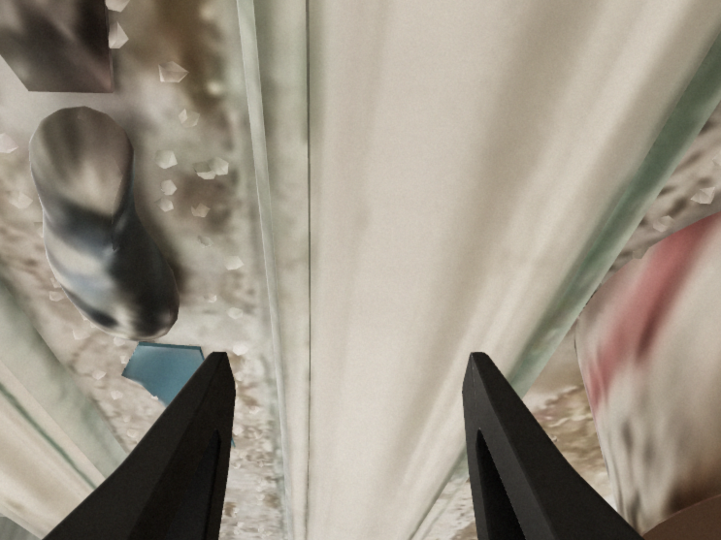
The range from the camera to the spot at pixel column 164, row 533 is 0.077 metres.
The spot at pixel column 491, row 276 lies at roughly 0.171 metres from the camera.
Given the spot at pixel column 692, row 249 and the spot at pixel column 513, row 513, the farther one from the lens is the spot at pixel column 692, row 249.
Comparing the spot at pixel column 664, row 379 and the spot at pixel column 202, row 387, the smaller distance from the camera belongs to the spot at pixel column 202, row 387.
Relative to the camera, the spot at pixel column 706, row 380 sits at a depth of 0.142 metres.
